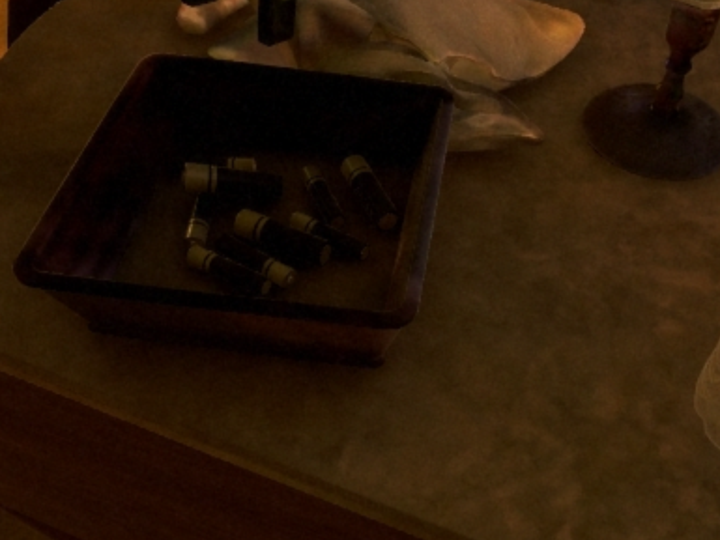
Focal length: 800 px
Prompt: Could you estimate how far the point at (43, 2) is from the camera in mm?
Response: 1470 mm from the camera.

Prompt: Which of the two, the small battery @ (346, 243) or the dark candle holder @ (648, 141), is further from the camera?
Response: The farther one is the dark candle holder.

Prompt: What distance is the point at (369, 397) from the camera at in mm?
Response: Somewhere near 359 mm.

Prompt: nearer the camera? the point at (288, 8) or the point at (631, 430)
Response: It's the point at (631, 430).

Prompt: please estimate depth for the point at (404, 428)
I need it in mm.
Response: Estimated at 347 mm.

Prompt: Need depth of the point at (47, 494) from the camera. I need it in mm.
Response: Depth: 517 mm.

